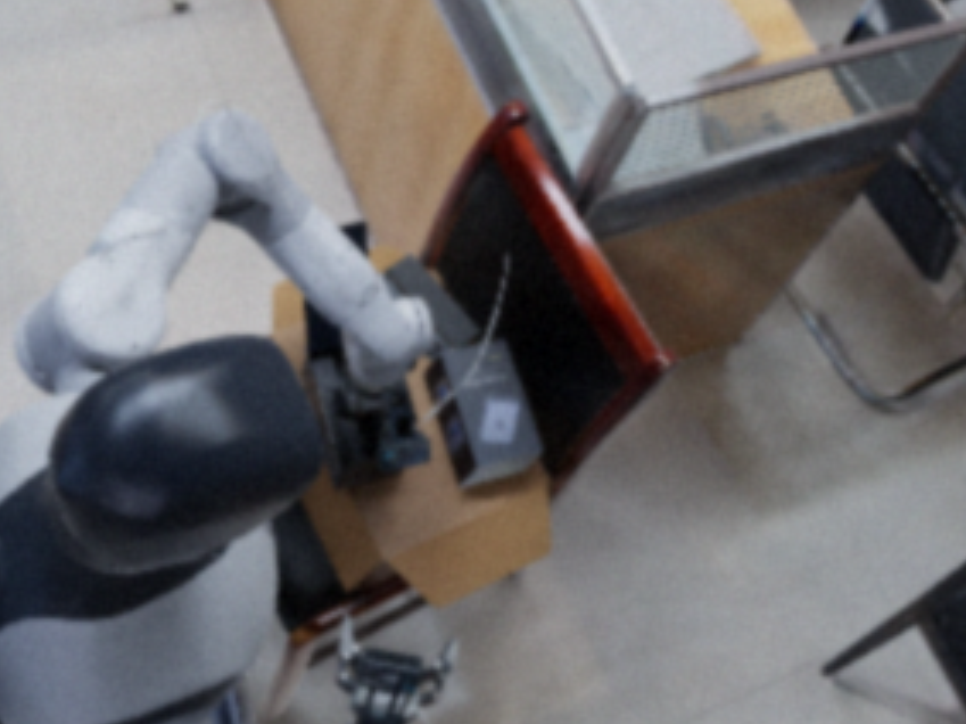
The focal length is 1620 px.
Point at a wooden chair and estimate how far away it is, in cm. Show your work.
Position in the image: (571, 380)
Edges: (467, 150), (614, 440)
Size in pixels = √((614 − 467)² + (440 − 150)²) = 325 px
True size ≈ 45.0 cm
Depth = focal length × true size ÷ size in pixels = 1620 × 45.0 ÷ 325 = 224.3 cm
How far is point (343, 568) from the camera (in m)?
2.227
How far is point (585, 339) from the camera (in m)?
2.175
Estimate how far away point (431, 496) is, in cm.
224.3
